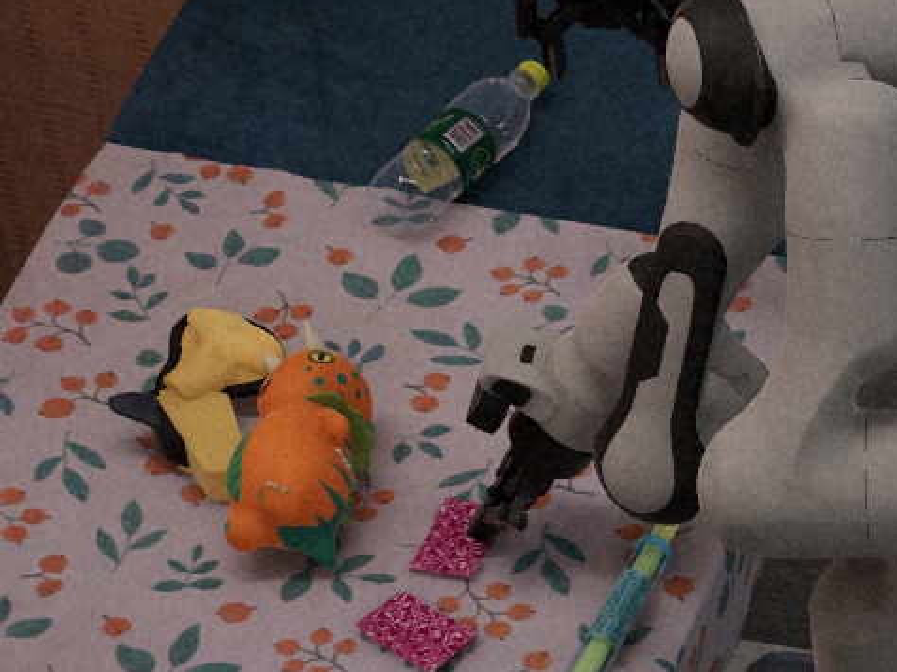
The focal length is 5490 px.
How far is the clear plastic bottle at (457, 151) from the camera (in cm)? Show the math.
Real size ≈ 6.4 cm
Edge pixels: (430, 123), (480, 175)
Size in the image = √((480 − 430)² + (175 − 123)²) = 72 px
Depth = focal length × real size ÷ size in the image = 5490 × 6.4 ÷ 72 = 488.0 cm
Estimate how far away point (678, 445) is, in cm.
425.6
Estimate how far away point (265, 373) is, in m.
4.683
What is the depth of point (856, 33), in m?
4.044
